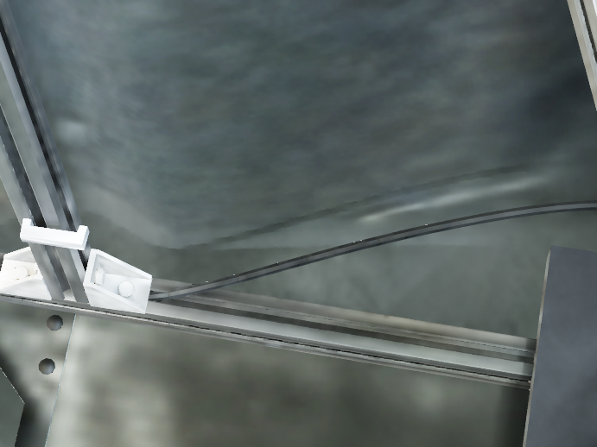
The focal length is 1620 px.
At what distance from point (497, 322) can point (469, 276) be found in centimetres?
9.5

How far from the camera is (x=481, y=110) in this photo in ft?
2.53

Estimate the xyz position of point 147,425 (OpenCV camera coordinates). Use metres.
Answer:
(-0.074, 0.099, 0.793)

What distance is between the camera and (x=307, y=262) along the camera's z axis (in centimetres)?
78.8

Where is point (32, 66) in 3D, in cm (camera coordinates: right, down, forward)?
(-11.4, -6.7, 69.8)

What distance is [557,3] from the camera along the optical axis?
70.6 cm

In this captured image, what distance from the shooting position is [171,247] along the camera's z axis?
2.770 feet

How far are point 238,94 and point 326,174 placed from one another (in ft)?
0.31

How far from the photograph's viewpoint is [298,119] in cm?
74.8

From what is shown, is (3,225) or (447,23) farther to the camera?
(3,225)

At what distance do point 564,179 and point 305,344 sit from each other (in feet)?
0.52

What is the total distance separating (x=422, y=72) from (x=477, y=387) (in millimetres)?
166

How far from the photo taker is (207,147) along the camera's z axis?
0.75 m

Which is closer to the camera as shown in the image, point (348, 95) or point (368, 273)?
point (348, 95)

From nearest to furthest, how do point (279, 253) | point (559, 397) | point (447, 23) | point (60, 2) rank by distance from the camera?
point (60, 2), point (447, 23), point (559, 397), point (279, 253)

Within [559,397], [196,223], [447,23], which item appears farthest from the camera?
[196,223]

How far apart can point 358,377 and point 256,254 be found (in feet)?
0.34

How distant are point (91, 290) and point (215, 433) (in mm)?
93

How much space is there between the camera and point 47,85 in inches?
28.08

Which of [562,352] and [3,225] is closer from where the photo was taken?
[562,352]

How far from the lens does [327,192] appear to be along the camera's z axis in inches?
32.04

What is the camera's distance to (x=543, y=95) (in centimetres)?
76.5

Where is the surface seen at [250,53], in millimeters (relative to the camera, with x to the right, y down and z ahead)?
(-20, -73, 692)
